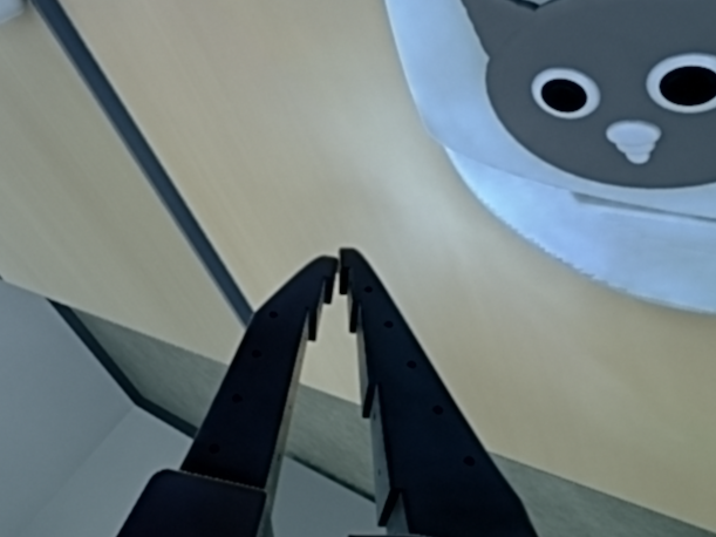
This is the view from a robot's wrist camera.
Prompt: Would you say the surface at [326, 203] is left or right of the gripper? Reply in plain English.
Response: To reach the surface at [326, 203], the hand has to go right.

